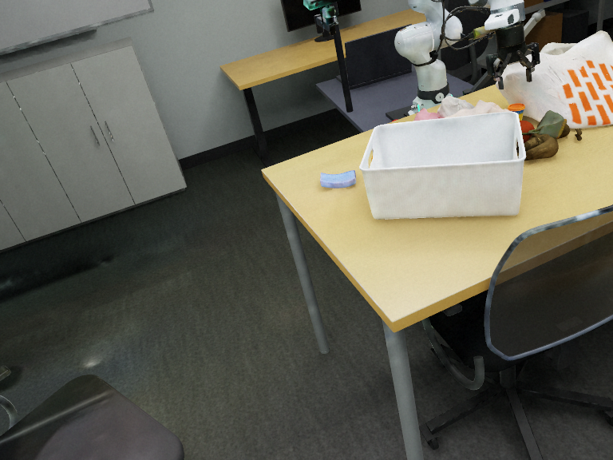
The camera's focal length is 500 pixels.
Prompt: Estimate how far the blue sponge @ (338,180) lies from the chair @ (575,289) in the physical scene. (Unit: m) Just the number.
Response: 0.70

Prompt: Please compute the straight-line distance between point (505,364) and the white plastic bin @ (476,183). (Unit: m) Just the number.
Response: 0.49

Prompt: distance from camera to the chair @ (575,289), in m? Just the number.
Response: 1.11

Prompt: What is the depth value of the white plastic bin @ (476,183), in m? Just the number.
Response: 1.16

Prompt: distance from camera to the blue sponge @ (338,180), in m? Just the number.
Response: 1.51

Prompt: Depth-wise, which is further back, point (599,55) or point (505,364)?
Response: point (599,55)

